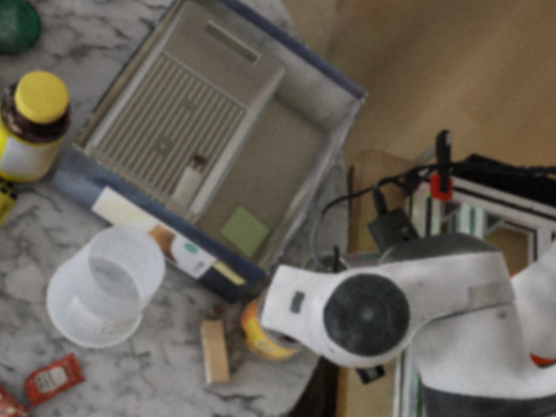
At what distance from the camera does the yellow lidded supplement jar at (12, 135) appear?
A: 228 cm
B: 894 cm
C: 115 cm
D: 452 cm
C
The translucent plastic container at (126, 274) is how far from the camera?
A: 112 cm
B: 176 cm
A
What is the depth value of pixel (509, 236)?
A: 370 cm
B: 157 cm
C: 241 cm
B
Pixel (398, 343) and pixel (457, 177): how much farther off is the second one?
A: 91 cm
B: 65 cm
B
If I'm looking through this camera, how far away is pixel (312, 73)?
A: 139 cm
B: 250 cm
A
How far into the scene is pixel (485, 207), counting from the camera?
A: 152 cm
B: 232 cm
A
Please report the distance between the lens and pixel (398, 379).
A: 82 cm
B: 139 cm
B
